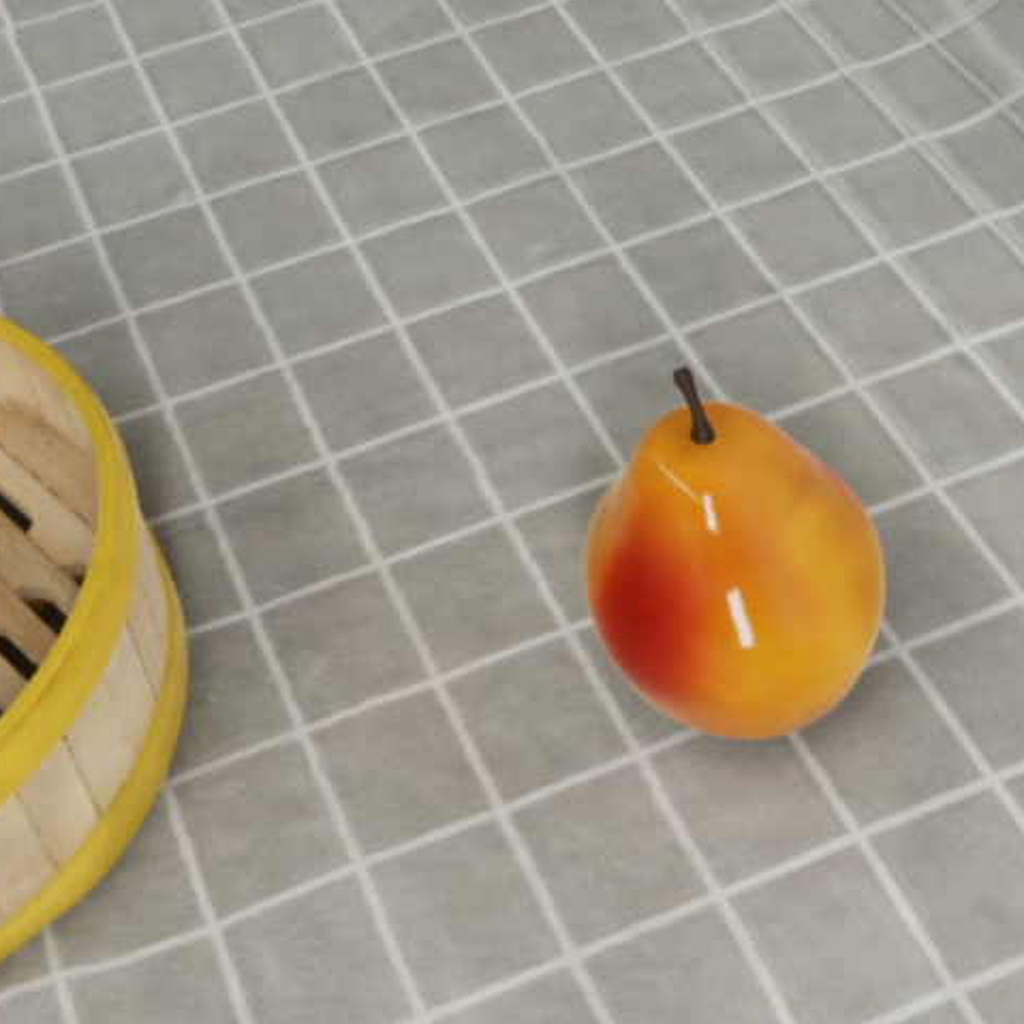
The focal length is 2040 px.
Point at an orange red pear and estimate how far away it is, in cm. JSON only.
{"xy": [719, 610], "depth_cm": 49.0}
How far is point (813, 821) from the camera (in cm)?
51.3
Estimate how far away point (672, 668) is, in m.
0.50
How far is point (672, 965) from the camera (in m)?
0.49
